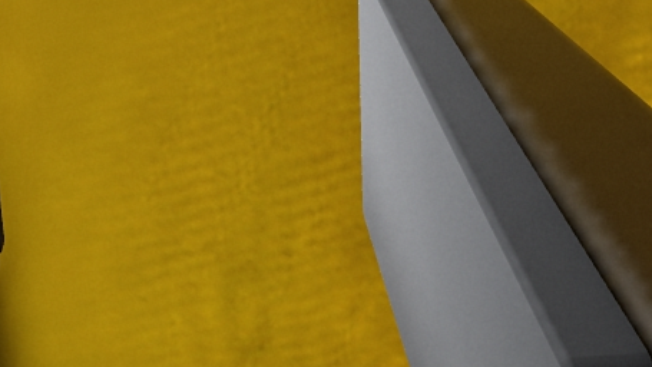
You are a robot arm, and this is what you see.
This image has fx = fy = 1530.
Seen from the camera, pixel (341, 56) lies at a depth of 15.9 centimetres.
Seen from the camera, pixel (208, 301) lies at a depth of 15.9 centimetres.
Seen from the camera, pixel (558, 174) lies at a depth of 6.7 centimetres.
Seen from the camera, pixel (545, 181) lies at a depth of 6.8 centimetres.
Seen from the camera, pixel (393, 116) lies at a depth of 9.4 centimetres.
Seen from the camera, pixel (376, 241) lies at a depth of 10.8 centimetres.
